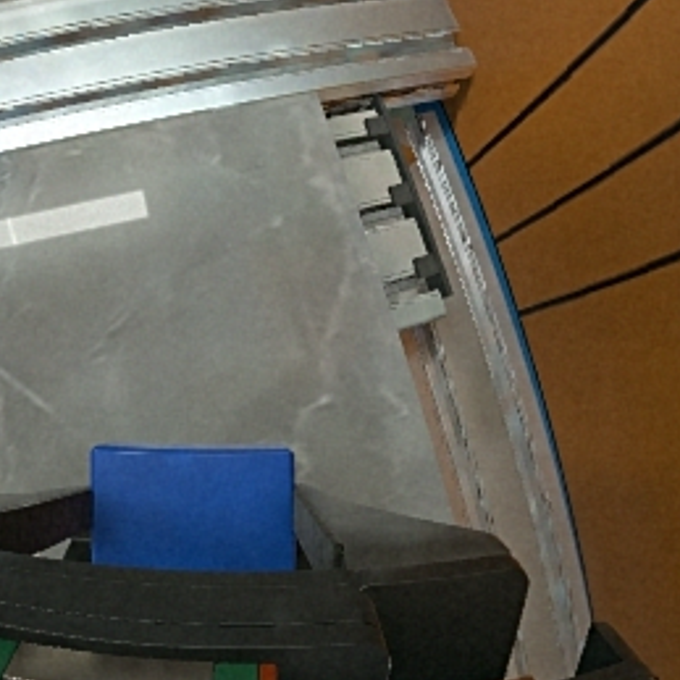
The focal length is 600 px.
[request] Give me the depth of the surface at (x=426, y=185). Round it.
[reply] 27 centimetres
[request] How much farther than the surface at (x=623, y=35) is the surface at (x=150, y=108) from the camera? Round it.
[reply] 4 centimetres
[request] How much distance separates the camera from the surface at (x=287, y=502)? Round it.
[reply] 13 centimetres
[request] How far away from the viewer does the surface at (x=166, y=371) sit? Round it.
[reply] 19 centimetres
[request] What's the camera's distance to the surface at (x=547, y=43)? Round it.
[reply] 19 centimetres
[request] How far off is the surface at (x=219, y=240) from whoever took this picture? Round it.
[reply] 19 centimetres
